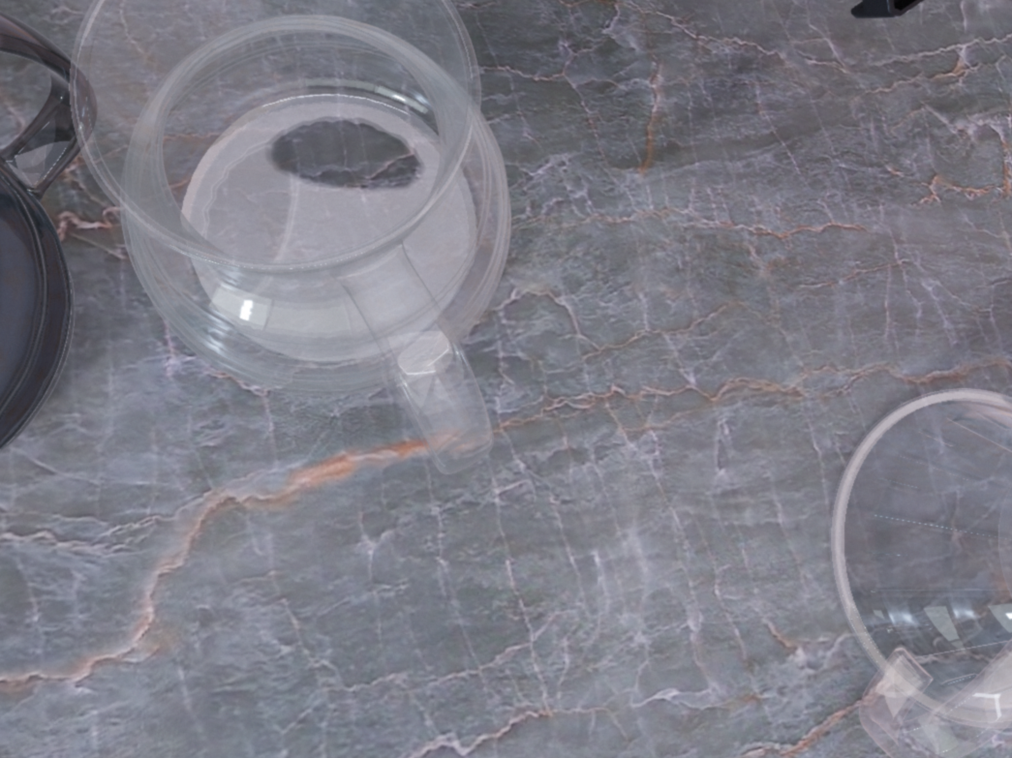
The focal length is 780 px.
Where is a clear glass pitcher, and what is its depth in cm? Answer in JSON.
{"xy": [313, 213], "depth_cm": 24.1}
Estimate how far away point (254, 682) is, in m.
0.216
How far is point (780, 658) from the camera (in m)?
0.241
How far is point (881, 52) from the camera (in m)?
0.293
